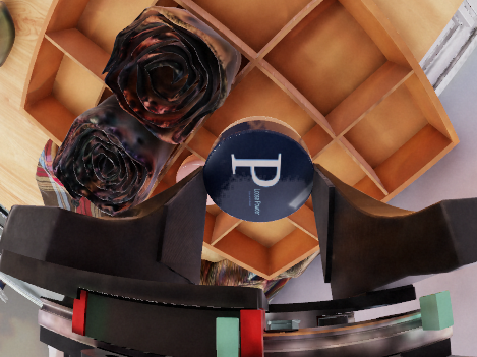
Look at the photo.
Prompt: Checking alignment with the rolled dark fabric at [153, 65]: does the arm go left or right?
Response: Left.

